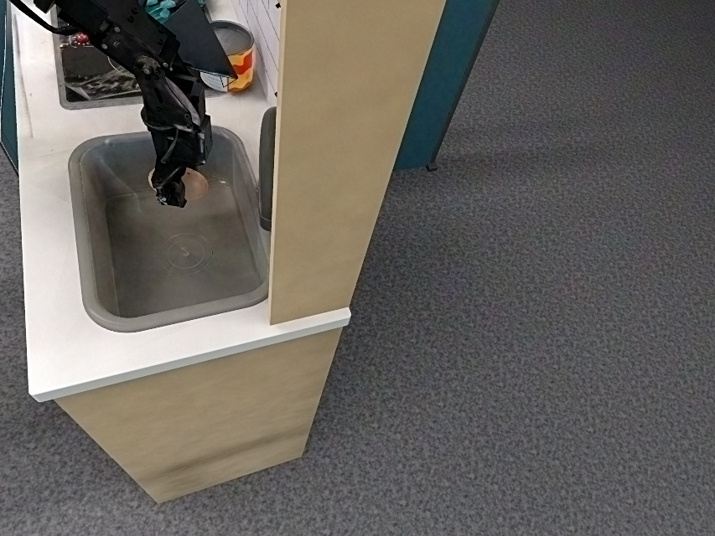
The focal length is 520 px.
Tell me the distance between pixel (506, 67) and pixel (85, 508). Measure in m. 1.8 metres
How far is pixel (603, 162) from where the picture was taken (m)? 1.7 metres
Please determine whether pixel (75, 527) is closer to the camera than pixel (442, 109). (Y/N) Y
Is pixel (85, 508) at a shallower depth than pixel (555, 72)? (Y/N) Y
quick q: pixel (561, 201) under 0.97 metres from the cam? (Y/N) N
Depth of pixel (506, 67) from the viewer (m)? 1.9 metres
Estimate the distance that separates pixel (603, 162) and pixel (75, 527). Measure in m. 1.7 metres
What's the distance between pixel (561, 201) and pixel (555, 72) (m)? 0.7 metres
